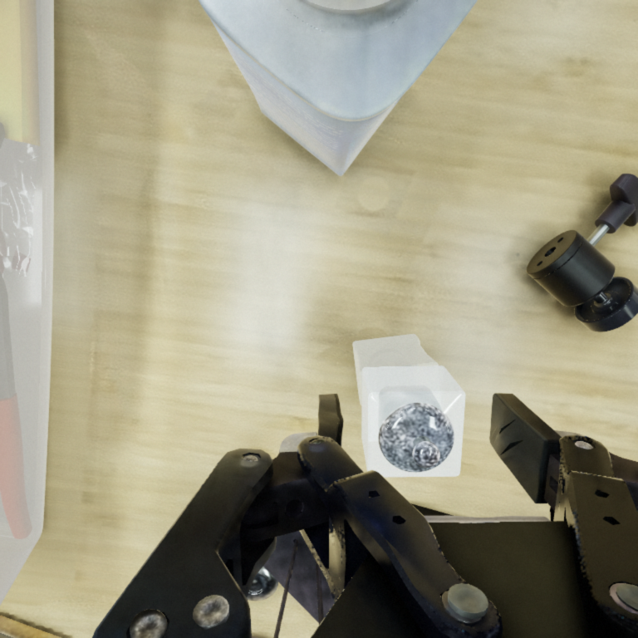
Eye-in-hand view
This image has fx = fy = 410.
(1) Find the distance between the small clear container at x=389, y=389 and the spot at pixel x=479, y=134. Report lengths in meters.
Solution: 0.138 meters
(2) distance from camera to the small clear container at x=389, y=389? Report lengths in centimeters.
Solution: 15.9 centimeters
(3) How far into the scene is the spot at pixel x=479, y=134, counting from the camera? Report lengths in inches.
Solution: 8.1 inches
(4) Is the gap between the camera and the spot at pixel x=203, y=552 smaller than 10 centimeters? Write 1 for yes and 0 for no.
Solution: 1
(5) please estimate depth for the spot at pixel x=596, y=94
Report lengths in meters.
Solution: 0.200 meters
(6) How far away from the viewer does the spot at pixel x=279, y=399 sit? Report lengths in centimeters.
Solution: 24.1 centimeters
